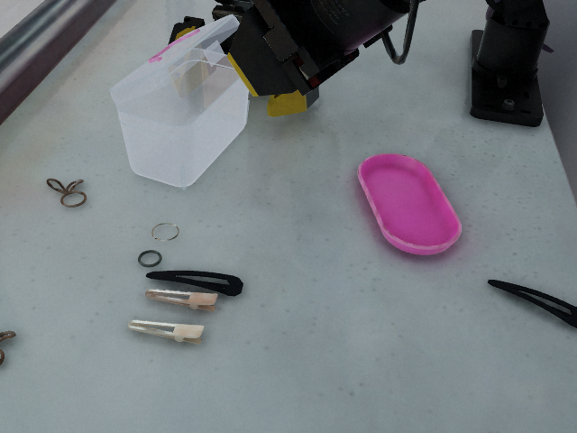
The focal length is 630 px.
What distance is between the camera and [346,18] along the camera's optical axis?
1.208ft

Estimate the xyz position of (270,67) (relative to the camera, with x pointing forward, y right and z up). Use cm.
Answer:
(41.5, -1.2, 9.8)

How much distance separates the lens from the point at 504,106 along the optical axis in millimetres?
620

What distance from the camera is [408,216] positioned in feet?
1.636

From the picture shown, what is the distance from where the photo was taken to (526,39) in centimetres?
63.5

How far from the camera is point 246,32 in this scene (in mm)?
411

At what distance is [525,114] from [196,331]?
0.405 metres

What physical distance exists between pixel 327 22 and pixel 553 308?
24.3 cm

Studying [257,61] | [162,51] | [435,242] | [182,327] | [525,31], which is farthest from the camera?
[525,31]

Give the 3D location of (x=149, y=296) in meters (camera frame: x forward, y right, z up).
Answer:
(0.419, -0.093, -0.053)

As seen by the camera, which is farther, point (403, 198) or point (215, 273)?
point (403, 198)

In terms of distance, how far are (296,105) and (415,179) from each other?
12.8 cm

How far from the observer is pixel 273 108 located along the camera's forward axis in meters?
0.562

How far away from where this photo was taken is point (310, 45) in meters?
0.382

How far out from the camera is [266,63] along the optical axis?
415 mm

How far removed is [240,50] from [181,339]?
0.194 m

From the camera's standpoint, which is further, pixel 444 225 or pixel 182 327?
pixel 444 225
